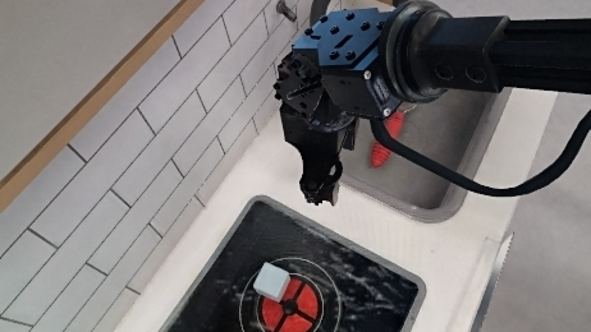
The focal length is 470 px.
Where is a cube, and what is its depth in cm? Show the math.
Position in the image: (273, 277)
Edge pixels: (258, 275), (286, 289)
Size in pixels = √((286 − 258)² + (289 − 275)²) = 31 px
Actual size ≈ 3.0 cm
Distance from the camera = focal length × actual size ÷ size in pixels = 470 × 3.0 ÷ 31 = 45.5 cm
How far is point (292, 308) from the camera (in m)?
0.423
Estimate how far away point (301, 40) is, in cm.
27.5
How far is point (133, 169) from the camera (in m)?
0.347
